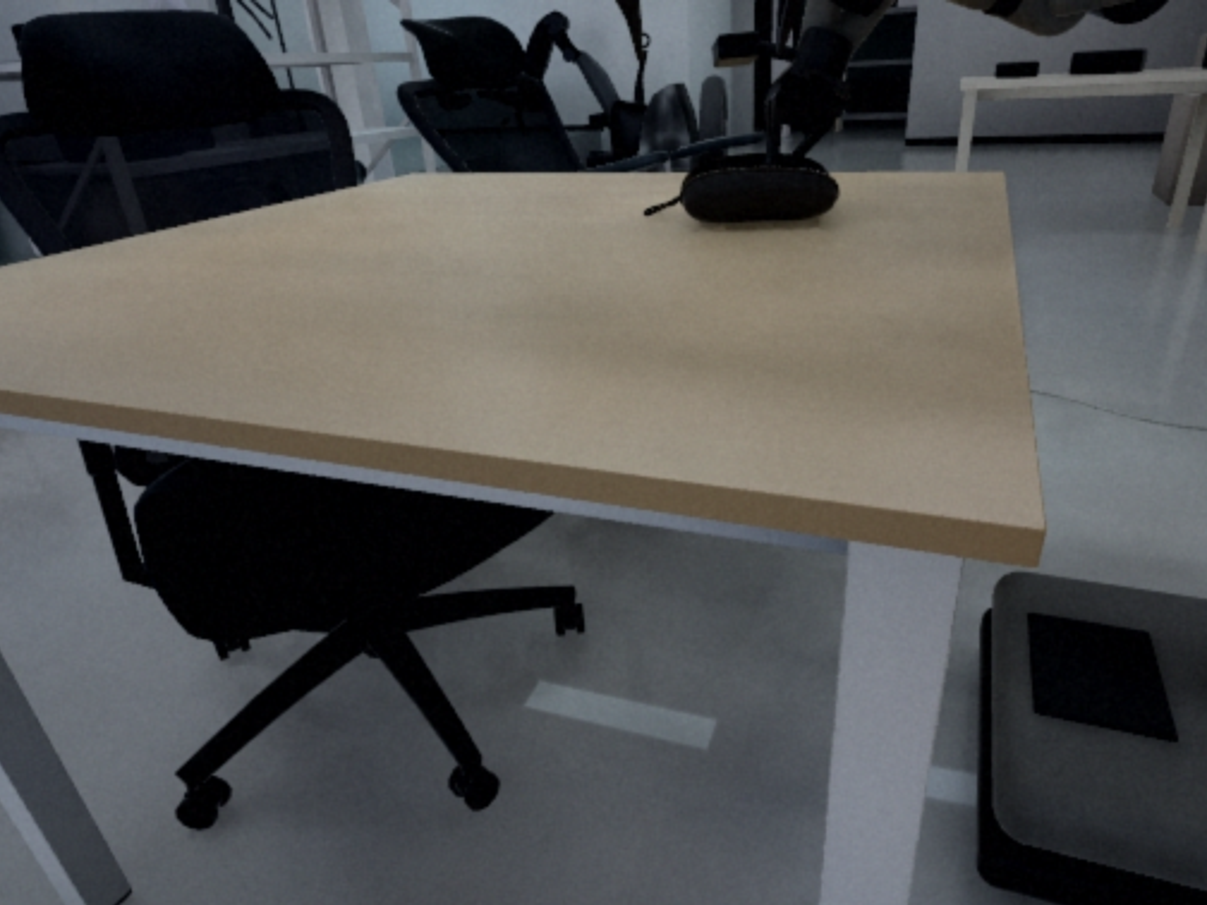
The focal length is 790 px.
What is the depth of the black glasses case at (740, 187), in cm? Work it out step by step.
Real size: about 16.3 cm
Opposite edges: (680, 191), (838, 183)
Size in pixels = sqrt((838 - 680)^2 + (191 - 183)^2) = 158 px
Depth = focal length * real size / size in pixels = 790 * 16.3 / 158 = 81.5 cm
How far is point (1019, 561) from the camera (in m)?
0.302
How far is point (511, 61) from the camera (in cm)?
193.0
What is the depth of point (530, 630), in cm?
143.6
